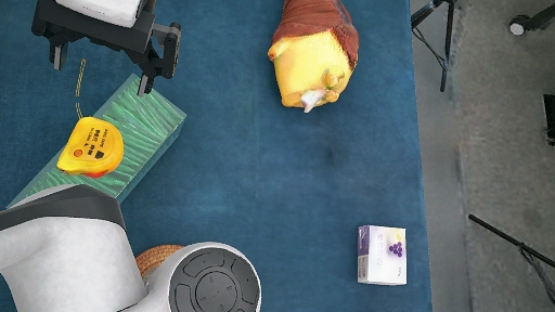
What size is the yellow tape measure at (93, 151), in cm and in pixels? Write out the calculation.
Actual span ≈ 7.4 cm
Endpoints: (82, 175), (108, 122)
Span in the image = √((108 − 82)² + (175 − 122)²) = 59 px
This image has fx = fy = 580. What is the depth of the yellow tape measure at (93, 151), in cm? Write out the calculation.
Distance = focal length × actual span / span in the image = 580 × 7.4 / 59 = 72.7 cm
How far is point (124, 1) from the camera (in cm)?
46.2
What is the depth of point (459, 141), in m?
1.88
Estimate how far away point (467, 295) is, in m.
1.74
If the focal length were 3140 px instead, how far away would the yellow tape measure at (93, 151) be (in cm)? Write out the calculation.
Distance = focal length × actual span / span in the image = 3140 × 7.4 / 59 = 393.8 cm
